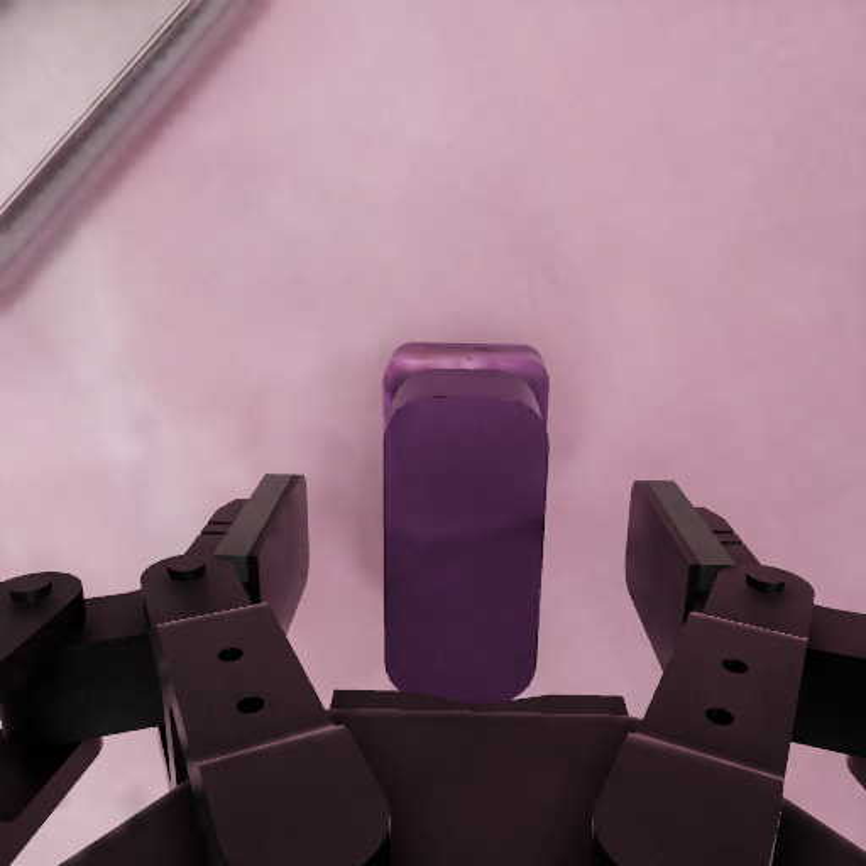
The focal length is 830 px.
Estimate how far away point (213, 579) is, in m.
0.109
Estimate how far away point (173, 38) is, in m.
0.148
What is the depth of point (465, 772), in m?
0.076
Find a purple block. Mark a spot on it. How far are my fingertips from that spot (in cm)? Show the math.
Where the fingertips would meet: at (467, 529), depth ≈ 15.4 cm
Purple block: at (437, 508), depth ≈ 14.4 cm
Ahead = object depth − fingertip depth = 14.4 − 15.4 = -1.0 cm
Right of the fingertips ≈ -0.6 cm
Down from the fingertips ≈ -0.5 cm
Straight-line distance = √(ahead² + right² + down²) = √((-1.0)² + (-0.6)² + (-0.5)²) = 1.3 cm
